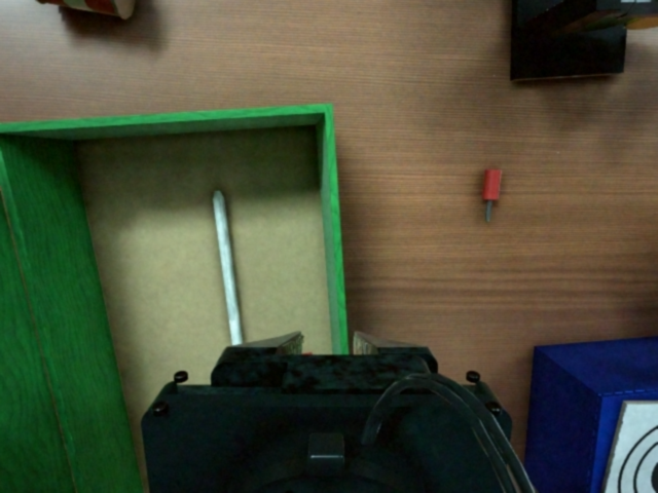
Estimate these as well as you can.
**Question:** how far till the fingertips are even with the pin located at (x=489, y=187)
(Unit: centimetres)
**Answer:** Roughly 13.4 cm.

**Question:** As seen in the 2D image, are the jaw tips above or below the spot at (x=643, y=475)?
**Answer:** The jaw tips appear above the spot at (x=643, y=475) in the 2D image.

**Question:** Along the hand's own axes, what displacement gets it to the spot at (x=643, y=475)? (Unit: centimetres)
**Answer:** Move 24.4 cm to the right, 14.5 cm down and 6.3 cm forward.

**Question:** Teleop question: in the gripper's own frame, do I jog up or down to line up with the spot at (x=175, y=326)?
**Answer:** You'd move down.

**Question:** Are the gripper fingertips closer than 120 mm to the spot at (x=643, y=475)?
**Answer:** No

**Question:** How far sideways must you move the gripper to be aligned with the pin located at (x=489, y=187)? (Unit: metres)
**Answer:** 0.133 m to the right, approximately.

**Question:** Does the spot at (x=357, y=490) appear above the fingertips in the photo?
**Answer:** No.

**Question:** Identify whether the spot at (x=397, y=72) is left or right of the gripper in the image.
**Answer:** From what I can see, right.

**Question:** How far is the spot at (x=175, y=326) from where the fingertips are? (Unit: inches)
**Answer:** 6.9 in in a straight line.

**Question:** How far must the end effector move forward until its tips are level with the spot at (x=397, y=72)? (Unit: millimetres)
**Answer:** Approximately 139 mm.

